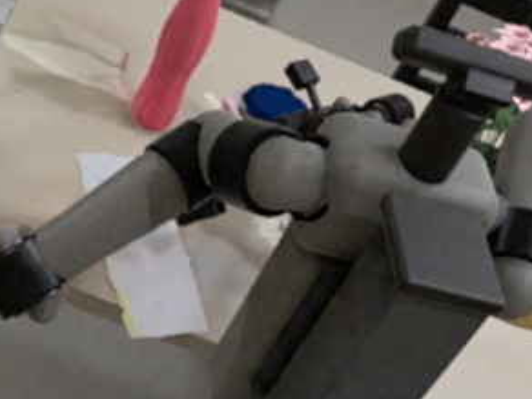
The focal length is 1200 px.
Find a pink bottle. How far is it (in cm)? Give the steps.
Location: (155, 115)
Edges: (156, 46), (197, 65)
Apparent span = sqrt((197 - 156)**2 + (65 - 46)**2) = 45 px
Real span ~ 7.0 cm
Depth = focal length * real span / apparent span = 1200 * 7.0 / 45 = 186.7 cm
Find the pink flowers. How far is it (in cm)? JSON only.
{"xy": [514, 31], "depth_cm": 183.2}
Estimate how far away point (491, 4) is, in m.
2.417
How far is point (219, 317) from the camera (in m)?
1.697
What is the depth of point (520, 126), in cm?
134.2
